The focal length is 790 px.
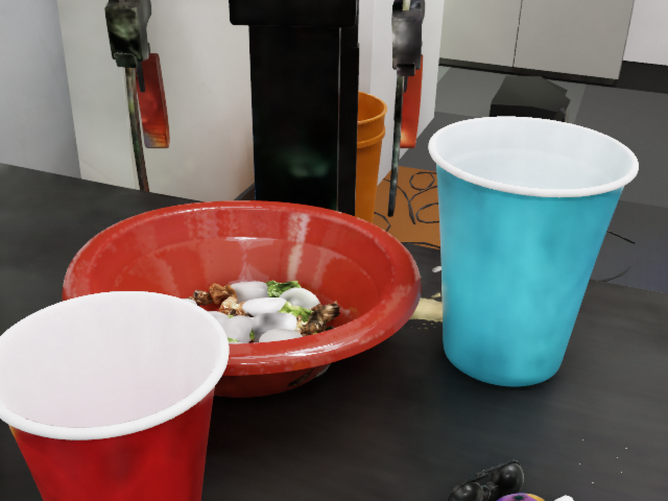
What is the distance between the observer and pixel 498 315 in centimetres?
37.8

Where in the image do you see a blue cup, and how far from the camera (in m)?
[549,190], 0.332 m

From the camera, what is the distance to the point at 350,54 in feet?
4.710

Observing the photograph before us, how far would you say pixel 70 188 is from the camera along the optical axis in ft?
1.986

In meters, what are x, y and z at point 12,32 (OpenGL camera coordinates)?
(-0.574, 0.388, -1.415)

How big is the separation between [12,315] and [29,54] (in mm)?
1157

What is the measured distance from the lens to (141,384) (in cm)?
30.1

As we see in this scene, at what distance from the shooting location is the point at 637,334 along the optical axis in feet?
1.476

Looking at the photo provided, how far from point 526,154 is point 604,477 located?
0.544ft

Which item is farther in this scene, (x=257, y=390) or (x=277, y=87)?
(x=277, y=87)

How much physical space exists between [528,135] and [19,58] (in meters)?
1.264

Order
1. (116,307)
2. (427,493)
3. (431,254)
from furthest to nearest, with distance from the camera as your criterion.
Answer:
1. (431,254)
2. (427,493)
3. (116,307)

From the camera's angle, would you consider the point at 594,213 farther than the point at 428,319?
No

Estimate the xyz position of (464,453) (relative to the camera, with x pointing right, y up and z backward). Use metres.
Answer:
(0.060, -0.092, -0.361)

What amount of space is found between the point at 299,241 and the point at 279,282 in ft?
0.089

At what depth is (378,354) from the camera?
1.400ft

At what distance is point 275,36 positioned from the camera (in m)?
0.644

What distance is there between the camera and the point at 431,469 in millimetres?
352
